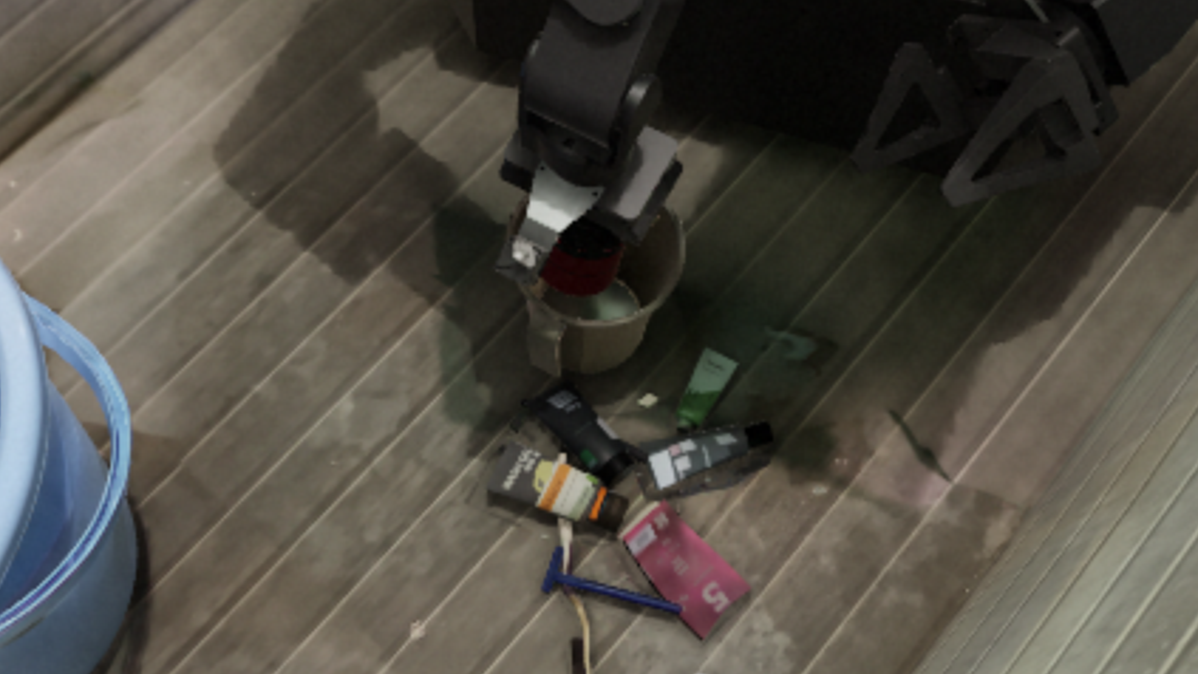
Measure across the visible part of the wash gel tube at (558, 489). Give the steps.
Real span ≈ 8.8 cm
Edges: (499, 464), (594, 505)
Apparent span = √((594 − 499)² + (505 − 464)²) = 103 px
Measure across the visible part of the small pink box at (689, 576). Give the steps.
Real span ≈ 10.6 cm
Edges: (637, 515), (721, 612)
Apparent span = √((721 − 637)² + (612 − 515)²) = 128 px
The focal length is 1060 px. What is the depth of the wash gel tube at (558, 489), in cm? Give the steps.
Depth = focal length × real span / apparent span = 1060 × 8.8 / 103 = 90.6 cm
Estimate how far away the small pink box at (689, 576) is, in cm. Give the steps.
Depth = focal length × real span / apparent span = 1060 × 10.6 / 128 = 87.8 cm
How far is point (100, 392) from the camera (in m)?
0.731
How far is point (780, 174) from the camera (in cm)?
102.1
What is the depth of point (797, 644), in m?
0.870
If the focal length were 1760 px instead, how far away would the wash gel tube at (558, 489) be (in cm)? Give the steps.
Depth = focal length × real span / apparent span = 1760 × 8.8 / 103 = 150.4 cm
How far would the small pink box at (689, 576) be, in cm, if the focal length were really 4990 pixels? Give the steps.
Depth = focal length × real span / apparent span = 4990 × 10.6 / 128 = 413.2 cm
